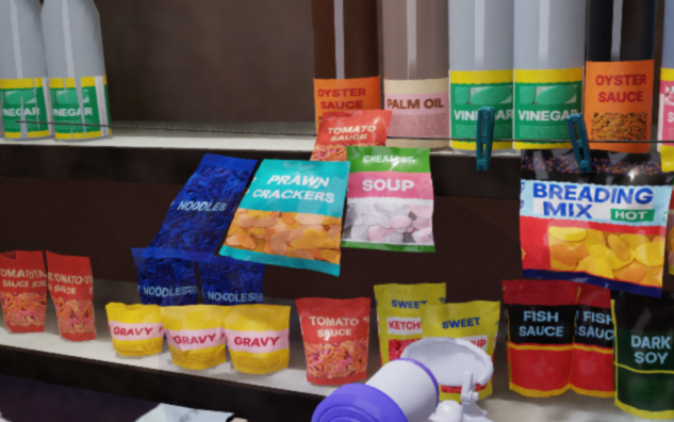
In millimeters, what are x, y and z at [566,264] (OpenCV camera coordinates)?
(218, 51, 747)

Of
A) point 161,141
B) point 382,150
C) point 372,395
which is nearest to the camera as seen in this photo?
point 372,395

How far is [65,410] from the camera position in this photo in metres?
1.003

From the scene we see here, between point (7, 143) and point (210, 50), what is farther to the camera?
point (210, 50)

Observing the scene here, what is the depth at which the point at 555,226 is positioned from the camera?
0.747 metres

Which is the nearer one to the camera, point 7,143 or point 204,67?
point 7,143

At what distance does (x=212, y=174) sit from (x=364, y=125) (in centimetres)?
19.1

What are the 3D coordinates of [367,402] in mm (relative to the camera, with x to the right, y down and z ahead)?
(24, 147, 605)

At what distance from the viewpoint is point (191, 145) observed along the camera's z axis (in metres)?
0.993

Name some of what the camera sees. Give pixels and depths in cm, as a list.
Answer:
- hanging breading sachet (557, 206): 74.9 cm

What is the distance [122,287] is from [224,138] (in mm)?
470

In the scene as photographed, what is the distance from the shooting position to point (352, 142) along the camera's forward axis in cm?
83.3

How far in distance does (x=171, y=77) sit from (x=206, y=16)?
0.118 meters

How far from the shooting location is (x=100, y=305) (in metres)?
1.303

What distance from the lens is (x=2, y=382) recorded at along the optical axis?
1100 millimetres

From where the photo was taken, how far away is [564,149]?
2.455ft

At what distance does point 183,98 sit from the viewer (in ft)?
4.244

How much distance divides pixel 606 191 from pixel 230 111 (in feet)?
2.288
